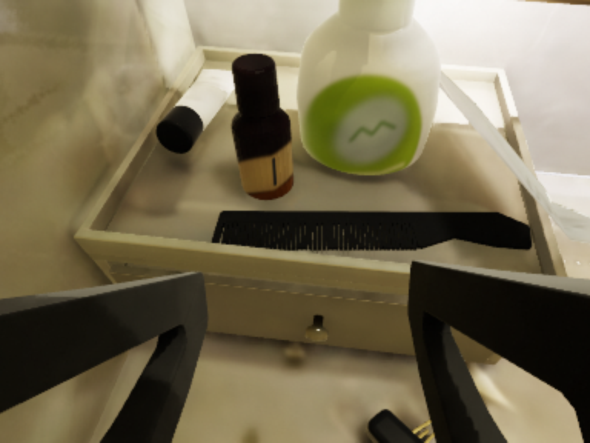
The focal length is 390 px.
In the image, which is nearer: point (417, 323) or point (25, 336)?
point (25, 336)

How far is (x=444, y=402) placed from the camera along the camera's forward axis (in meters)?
0.068

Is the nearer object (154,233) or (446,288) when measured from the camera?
(446,288)

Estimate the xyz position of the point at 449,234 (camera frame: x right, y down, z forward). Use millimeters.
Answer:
(87, 7, 213)

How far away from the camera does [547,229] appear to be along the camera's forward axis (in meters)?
0.203

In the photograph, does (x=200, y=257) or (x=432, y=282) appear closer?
(x=432, y=282)

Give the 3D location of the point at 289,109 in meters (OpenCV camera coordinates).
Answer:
(-0.004, -0.084, 0.297)

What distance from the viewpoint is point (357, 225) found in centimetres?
22.1

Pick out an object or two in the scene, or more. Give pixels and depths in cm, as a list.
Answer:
- small dark bottle (274,154): 21.3 cm
- white strip (583,231): 16.8 cm
- black comb (495,229): 21.4 cm
- white soap bottle (363,93): 20.1 cm
- white tube (205,100): 27.7 cm

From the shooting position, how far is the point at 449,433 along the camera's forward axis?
65 mm

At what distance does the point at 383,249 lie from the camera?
0.212 m

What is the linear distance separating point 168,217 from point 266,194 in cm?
5.9

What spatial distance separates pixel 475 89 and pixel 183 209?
9.57 inches

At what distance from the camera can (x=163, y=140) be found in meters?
0.261

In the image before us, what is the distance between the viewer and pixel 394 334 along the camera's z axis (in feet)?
0.800

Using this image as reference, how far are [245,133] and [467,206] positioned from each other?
0.452 ft

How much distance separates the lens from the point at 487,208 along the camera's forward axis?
0.747 feet

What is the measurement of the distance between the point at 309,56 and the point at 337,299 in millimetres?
133
